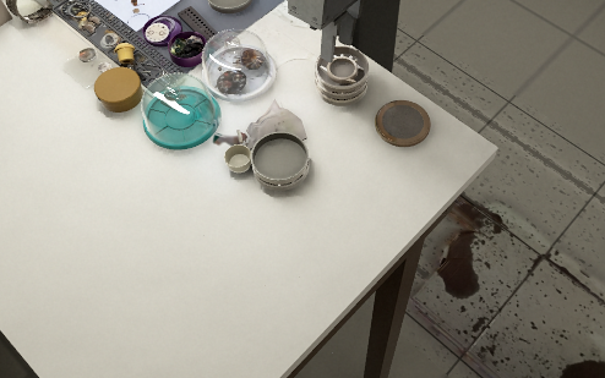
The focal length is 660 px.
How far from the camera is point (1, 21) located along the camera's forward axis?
3.090 feet

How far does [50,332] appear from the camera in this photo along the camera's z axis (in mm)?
724

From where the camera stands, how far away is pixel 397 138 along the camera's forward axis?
2.684 ft

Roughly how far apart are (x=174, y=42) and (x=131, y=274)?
333mm

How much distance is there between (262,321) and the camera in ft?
2.357

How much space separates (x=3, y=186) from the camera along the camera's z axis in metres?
0.816

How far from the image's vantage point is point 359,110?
0.849 metres

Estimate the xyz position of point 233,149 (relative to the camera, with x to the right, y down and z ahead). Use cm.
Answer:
(-8.4, -4.8, 81.2)

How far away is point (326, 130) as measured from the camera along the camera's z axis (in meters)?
0.837

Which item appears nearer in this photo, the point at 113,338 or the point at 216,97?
the point at 113,338

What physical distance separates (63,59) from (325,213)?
1.403ft

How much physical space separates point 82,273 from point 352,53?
0.421 meters

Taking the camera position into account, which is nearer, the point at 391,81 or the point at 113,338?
the point at 113,338

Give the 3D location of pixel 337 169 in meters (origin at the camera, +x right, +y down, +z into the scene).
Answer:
(0.043, -0.024, 0.807)

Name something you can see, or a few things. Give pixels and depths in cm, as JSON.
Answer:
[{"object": "round grey container", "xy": [287, 157], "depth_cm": 80.1}]

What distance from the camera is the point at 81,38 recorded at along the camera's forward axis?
0.929m

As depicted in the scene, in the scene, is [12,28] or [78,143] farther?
[12,28]

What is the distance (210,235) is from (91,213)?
0.473ft
